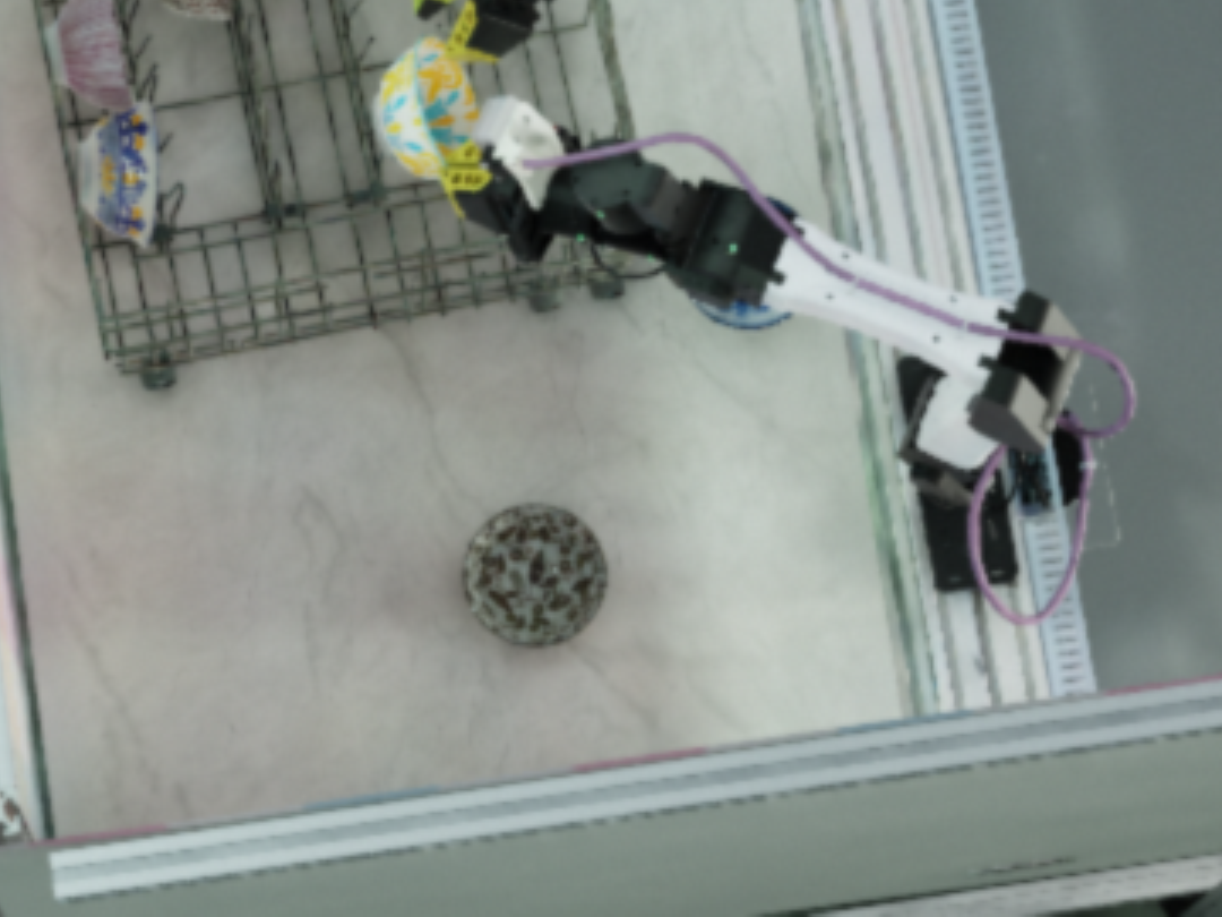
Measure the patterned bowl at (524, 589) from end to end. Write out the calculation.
Physical span ≈ 11.7 cm
Edge pixels: (485, 626), (587, 524)
Apparent span = √((587 - 485)² + (626 - 524)²) = 144 px
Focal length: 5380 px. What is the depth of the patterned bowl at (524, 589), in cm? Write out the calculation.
Depth = focal length · physical span / apparent span = 5380 · 11.7 / 144 = 437.1 cm
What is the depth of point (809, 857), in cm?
415.4
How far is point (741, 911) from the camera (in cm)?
443.1
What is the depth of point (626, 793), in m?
3.468
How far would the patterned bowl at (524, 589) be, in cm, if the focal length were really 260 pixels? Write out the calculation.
Depth = focal length · physical span / apparent span = 260 · 11.7 / 144 = 21.1 cm
